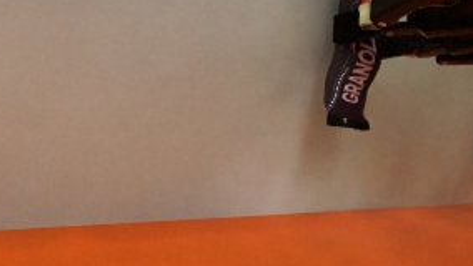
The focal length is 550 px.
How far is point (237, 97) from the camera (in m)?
0.382
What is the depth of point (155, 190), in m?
0.362
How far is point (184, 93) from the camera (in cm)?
35.4
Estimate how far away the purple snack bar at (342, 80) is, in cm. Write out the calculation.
Actual size ≈ 3.3 cm
Edge pixels: (326, 77), (369, 85)
Size in the image = √((369 - 326)² + (85 - 77)²) = 44 px
Distance = focal length · actual size / size in the image = 550 · 3.3 / 44 = 41.2 cm
